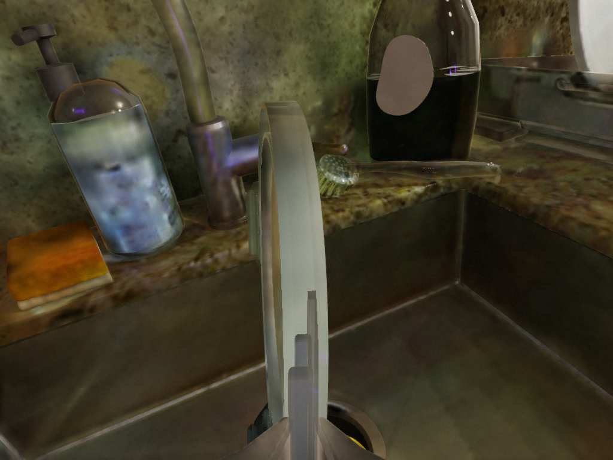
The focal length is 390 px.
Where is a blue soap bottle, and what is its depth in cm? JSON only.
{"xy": [126, 197], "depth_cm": 34.6}
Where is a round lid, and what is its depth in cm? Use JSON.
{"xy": [304, 377], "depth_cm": 7.6}
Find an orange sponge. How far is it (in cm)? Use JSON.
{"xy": [51, 253], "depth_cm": 34.7}
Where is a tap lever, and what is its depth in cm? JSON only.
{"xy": [342, 147], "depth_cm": 36.3}
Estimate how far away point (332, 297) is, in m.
0.44
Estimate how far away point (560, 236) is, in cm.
34.9
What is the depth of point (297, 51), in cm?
46.6
